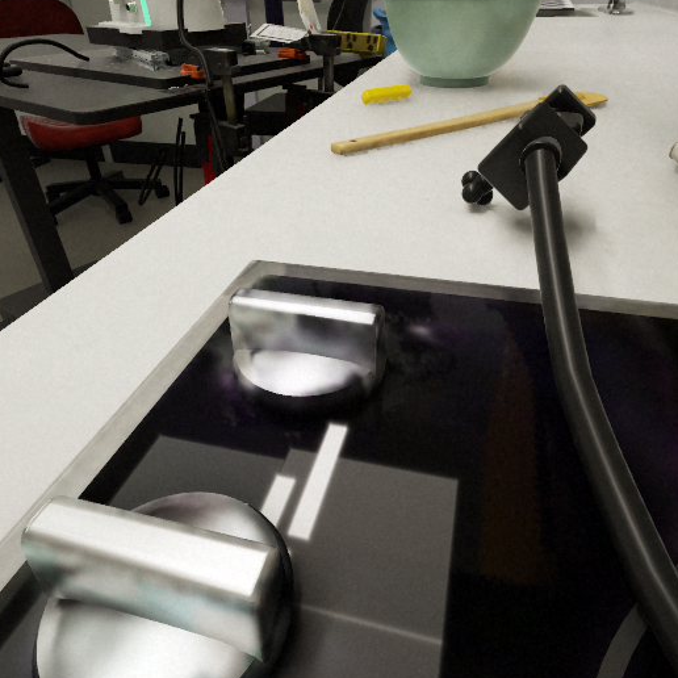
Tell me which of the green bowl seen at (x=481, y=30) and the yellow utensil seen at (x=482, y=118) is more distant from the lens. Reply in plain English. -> The farther one is the green bowl.
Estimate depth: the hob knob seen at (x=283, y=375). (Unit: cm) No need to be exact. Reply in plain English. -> 13 cm from the camera.
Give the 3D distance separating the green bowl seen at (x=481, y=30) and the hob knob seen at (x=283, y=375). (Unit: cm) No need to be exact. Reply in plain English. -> Looks like 47 cm.
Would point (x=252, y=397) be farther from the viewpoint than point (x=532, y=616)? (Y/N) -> Y.
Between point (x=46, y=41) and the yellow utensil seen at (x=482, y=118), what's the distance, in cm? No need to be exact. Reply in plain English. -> roughly 66 cm
